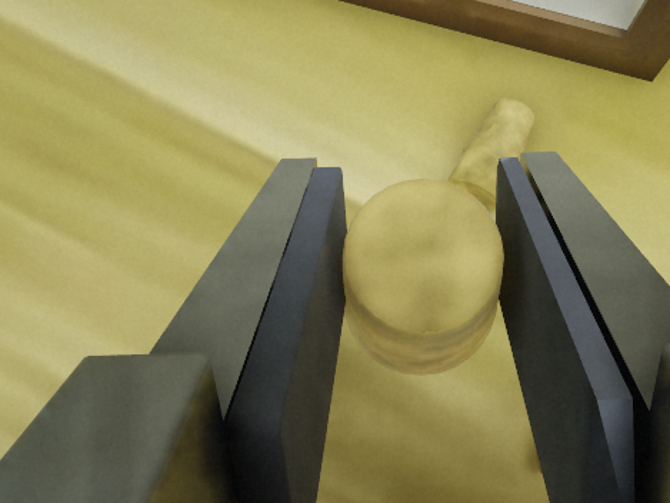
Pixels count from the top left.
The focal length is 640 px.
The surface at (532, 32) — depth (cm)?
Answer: 20.8 centimeters.
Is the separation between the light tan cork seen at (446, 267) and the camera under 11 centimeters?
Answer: Yes.
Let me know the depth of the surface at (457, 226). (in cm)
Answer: 5.9 centimeters.
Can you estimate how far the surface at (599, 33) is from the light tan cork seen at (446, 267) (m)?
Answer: 0.173 meters.
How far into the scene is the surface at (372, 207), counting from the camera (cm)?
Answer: 6.0 centimeters.
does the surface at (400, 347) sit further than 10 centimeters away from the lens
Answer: No.
